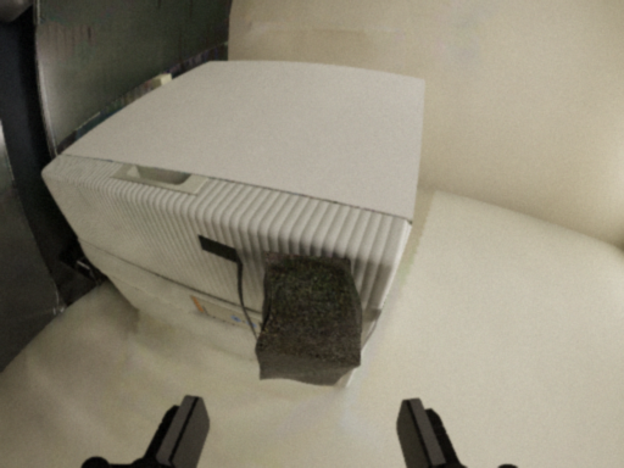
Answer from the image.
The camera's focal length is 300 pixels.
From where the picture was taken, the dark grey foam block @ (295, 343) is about 16 cm away.
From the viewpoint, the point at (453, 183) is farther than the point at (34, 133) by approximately 68 cm.
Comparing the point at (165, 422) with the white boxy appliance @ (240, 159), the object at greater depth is the white boxy appliance @ (240, 159).
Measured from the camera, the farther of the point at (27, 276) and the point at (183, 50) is the point at (183, 50).
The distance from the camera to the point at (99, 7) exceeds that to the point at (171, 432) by 19 cm.
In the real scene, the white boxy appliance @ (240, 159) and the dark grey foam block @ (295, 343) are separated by 17 cm, point to point.
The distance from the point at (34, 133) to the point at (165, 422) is 60 cm.
